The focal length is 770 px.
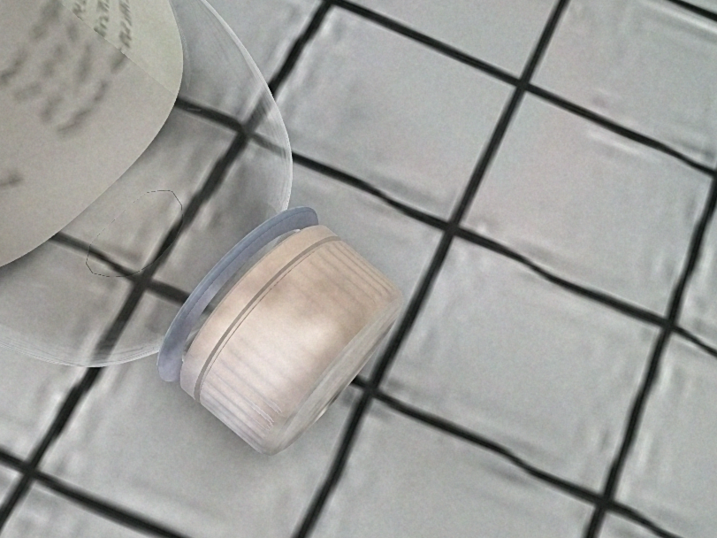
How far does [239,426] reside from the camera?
0.11 meters

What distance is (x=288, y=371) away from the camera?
102 millimetres

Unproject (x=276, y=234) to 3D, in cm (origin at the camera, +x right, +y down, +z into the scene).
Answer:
(-1.2, -0.5, 11.1)

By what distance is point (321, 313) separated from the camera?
0.340 feet

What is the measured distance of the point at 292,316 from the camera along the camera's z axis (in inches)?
4.07

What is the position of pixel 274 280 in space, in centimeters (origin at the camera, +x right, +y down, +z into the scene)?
(-1.1, 0.2, 10.5)

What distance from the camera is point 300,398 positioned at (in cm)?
10.2

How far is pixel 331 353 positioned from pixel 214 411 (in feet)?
0.07

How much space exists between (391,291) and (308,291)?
0.01 metres

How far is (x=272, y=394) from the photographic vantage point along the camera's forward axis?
0.10 m

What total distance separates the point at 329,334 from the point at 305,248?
0.53 inches

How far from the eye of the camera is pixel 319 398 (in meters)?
0.11

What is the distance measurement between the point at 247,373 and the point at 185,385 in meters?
0.01

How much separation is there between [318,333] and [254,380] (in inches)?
0.42

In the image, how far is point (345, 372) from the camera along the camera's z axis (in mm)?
118

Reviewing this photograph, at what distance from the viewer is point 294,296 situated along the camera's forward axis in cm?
10.4

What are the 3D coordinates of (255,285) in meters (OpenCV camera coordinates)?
(-0.014, 0.002, 0.104)
